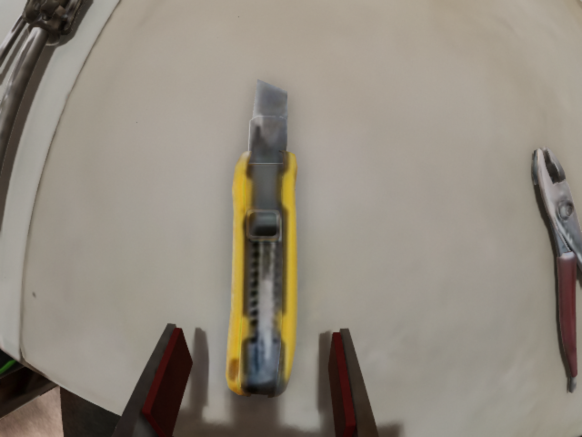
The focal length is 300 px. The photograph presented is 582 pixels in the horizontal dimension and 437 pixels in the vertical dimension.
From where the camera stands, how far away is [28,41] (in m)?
0.154

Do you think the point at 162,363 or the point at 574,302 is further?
the point at 574,302

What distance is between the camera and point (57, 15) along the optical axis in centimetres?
16.5

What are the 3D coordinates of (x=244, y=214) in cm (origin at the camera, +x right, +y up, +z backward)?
(-2.3, 0.2, -14.9)

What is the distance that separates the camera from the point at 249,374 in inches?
5.63

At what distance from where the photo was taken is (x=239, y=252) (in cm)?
14.6

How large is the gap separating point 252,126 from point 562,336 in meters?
0.266

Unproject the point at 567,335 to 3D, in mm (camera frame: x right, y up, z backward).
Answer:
(205, -87, -145)

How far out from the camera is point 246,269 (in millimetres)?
151

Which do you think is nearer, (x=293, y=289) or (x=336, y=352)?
(x=336, y=352)

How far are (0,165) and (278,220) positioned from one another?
0.745 feet

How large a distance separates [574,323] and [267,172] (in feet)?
0.797

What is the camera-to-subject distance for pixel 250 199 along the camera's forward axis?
15.6 centimetres

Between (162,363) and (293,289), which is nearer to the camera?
(162,363)

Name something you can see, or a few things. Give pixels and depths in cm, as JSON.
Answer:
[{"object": "yellow utility knife", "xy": [255, 297], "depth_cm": 14.9}, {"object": "red handled pliers", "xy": [567, 253], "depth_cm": 15.0}]

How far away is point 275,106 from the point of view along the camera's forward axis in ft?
0.532

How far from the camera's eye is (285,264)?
146mm
